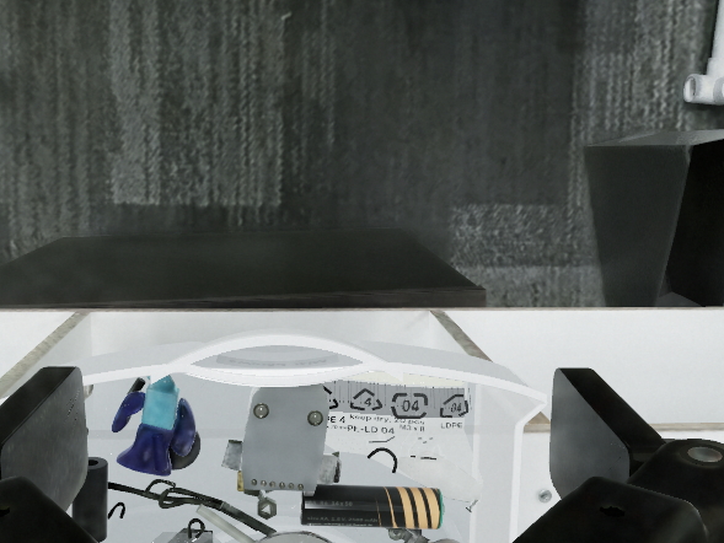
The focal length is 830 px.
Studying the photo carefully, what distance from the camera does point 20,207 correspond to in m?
1.196

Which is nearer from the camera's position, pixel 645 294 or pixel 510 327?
pixel 510 327

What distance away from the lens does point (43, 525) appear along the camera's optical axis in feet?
0.259

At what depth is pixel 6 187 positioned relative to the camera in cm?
119.0

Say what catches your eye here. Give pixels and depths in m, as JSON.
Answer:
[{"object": "black looped cord", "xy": [164, 505], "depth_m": 0.289}, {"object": "gray flat component", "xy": [284, 415], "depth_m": 0.277}, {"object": "battery", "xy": [422, 501], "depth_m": 0.291}]

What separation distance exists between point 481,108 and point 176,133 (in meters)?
0.454

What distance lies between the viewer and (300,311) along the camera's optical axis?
2.329 feet

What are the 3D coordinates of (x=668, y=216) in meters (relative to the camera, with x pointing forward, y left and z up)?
(1.014, -0.369, 0.066)

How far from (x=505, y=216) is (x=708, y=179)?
29.7cm

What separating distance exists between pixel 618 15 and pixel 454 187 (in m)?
0.351

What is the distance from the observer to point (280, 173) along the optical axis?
1226 millimetres

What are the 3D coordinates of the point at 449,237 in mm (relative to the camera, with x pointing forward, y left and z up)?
(1267, -133, 52)

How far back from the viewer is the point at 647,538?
0.079m

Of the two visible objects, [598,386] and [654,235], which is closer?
[598,386]

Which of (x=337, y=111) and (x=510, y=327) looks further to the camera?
(x=337, y=111)

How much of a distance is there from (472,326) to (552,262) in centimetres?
59.8

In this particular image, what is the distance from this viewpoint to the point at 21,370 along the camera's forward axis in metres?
0.515

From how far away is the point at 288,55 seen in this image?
3.936 ft
